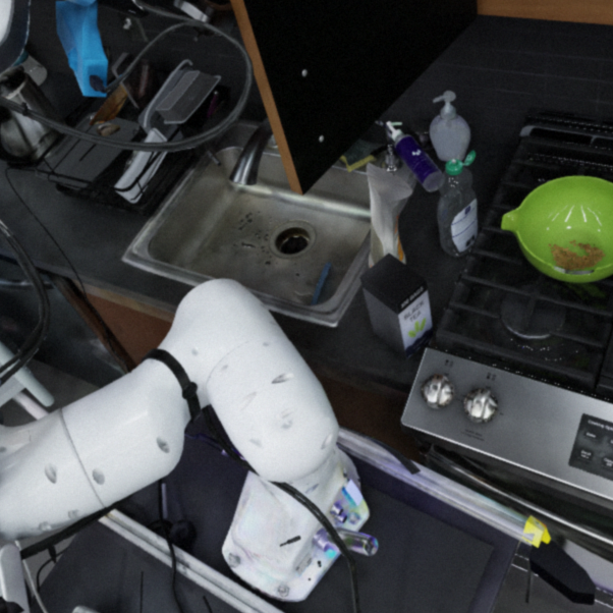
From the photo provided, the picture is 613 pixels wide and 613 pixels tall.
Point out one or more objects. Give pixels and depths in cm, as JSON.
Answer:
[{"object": "clear dish soap bottle", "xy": [459, 236], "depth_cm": 134.1}, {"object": "green bowl", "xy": [576, 200], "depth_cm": 122.2}]

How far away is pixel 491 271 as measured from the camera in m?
1.30

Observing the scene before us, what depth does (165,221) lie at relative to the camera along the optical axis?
1.62 metres

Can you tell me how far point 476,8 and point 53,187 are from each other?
3.921 feet

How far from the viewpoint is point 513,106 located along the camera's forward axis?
144.7 centimetres

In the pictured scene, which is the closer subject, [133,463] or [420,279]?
[133,463]

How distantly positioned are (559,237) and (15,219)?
4.145 ft

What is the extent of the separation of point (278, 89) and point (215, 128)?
0.514 feet

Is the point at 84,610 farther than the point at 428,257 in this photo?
No

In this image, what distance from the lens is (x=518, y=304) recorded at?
1.23 meters

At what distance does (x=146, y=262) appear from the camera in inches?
61.18

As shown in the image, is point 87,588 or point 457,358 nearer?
point 87,588

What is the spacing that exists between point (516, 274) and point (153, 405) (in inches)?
31.97

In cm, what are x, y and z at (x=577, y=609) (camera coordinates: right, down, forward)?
(61.6, 68.5, 169.5)

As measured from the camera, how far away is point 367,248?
1.45 m

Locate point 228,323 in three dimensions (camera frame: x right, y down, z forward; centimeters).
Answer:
(-8.3, 1.7, 76.3)

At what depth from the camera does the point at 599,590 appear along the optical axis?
150.7 cm

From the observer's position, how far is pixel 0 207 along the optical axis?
5.838ft
